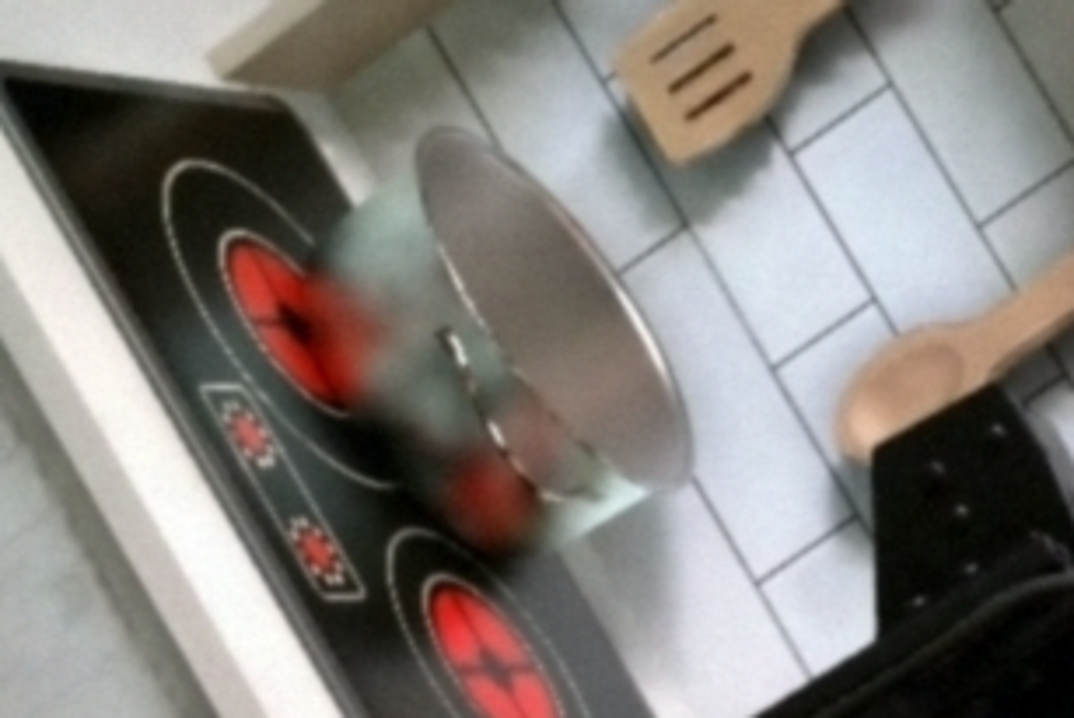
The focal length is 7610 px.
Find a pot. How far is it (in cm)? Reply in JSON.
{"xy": [414, 309], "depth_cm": 206.0}
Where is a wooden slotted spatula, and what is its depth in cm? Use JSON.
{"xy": [778, 40], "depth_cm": 214.9}
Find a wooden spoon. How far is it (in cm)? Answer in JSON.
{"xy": [1044, 302], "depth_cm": 212.6}
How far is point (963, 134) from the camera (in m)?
2.157
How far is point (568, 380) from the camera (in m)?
2.165
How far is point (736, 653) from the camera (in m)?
2.181
